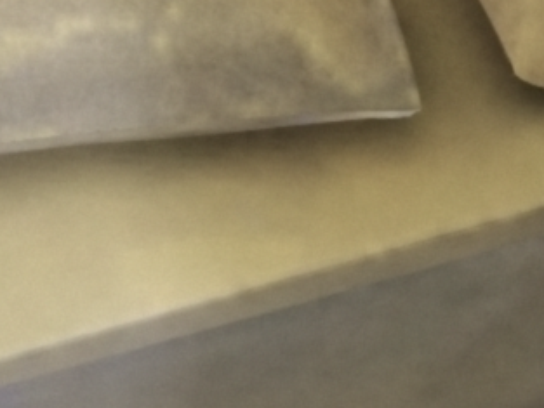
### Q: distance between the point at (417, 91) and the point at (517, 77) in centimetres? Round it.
I'd say 3 cm.

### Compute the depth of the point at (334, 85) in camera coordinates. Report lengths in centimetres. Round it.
I'd estimate 116 cm.

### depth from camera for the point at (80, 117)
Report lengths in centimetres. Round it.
Its depth is about 116 cm.

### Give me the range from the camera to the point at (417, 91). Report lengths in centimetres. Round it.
Roughly 117 cm from the viewpoint.

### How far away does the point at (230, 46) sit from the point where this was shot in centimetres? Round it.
Roughly 115 cm from the viewpoint.

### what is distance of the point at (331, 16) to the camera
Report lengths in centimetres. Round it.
It's 116 cm away.

